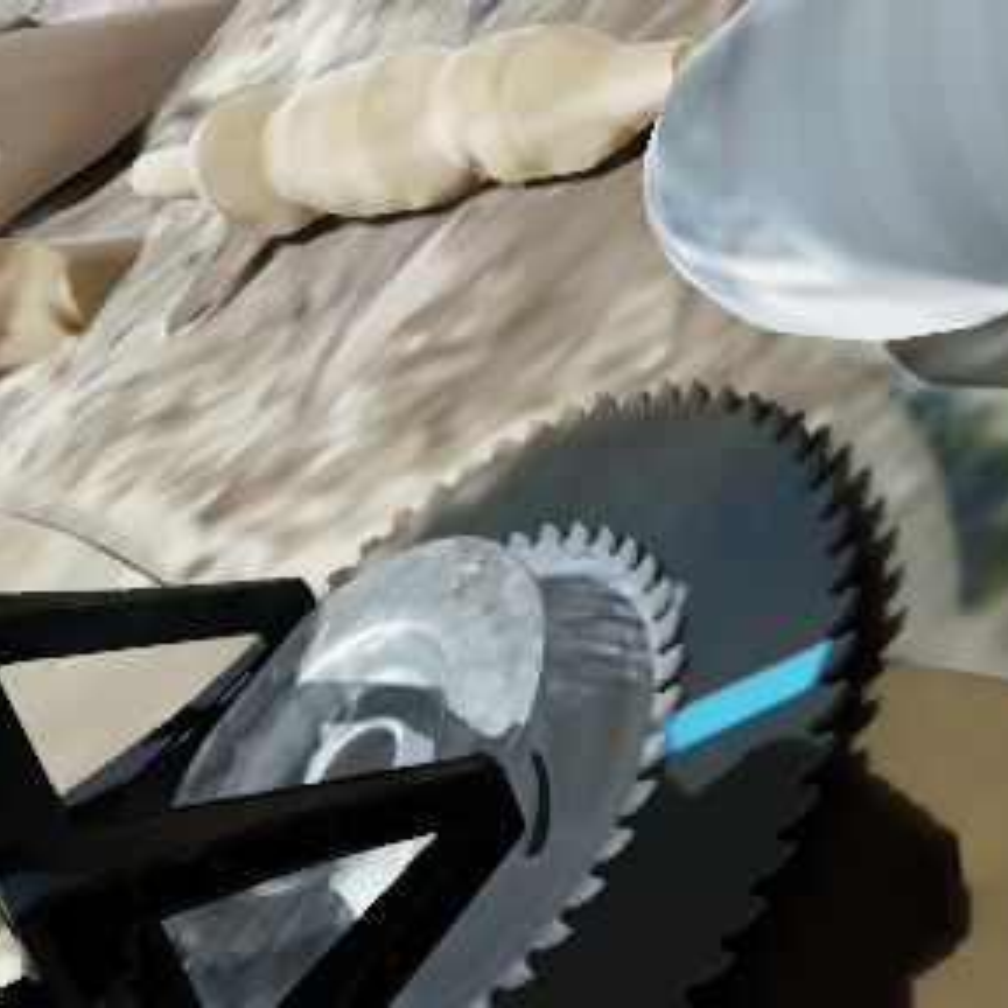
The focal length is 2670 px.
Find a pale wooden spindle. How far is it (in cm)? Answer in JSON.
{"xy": [355, 141], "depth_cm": 62.3}
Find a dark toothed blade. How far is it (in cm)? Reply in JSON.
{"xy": [740, 537], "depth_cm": 45.0}
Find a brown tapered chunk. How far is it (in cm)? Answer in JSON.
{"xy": [5, 148], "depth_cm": 83.4}
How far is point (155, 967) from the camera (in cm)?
39.5
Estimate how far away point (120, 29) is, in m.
0.856
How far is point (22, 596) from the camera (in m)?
0.483
